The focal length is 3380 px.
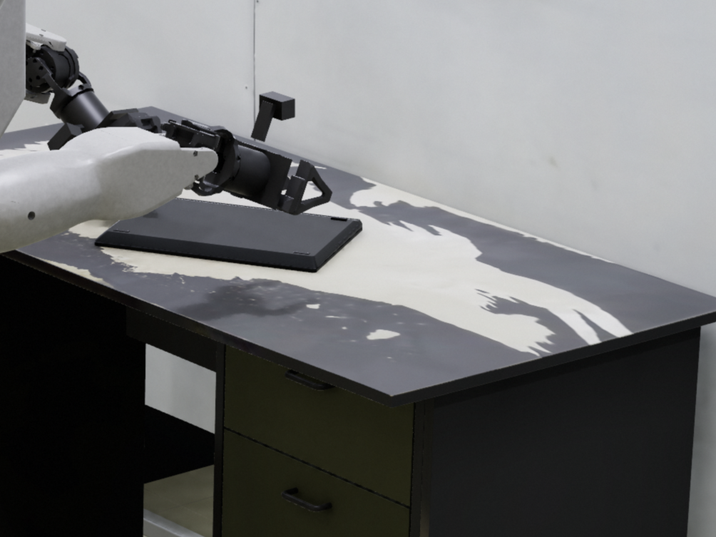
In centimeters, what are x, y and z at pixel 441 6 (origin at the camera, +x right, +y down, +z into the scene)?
(11.4, -35.7, 459.6)

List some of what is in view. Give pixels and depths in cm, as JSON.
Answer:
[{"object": "closed laptop", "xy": [215, 234], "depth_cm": 446.8}]

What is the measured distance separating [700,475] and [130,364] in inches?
43.89

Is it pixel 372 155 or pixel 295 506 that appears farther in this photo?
pixel 372 155

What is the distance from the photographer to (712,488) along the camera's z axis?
4.413 m

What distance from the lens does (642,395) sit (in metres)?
4.265

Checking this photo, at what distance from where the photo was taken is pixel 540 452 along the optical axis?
4162 mm

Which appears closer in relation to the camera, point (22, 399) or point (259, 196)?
point (259, 196)

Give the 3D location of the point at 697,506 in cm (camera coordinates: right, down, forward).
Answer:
(44.6, 31.3, 443.9)

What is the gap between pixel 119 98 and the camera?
5209mm

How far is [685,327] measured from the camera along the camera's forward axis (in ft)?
13.917

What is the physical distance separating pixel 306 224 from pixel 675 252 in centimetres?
50.3

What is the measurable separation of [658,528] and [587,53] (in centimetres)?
62.4

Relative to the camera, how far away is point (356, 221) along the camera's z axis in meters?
4.550

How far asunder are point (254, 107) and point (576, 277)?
2.532 feet

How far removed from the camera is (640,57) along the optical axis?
433.6 centimetres

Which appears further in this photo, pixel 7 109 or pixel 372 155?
pixel 372 155

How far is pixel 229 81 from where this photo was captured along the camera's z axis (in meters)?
5.007
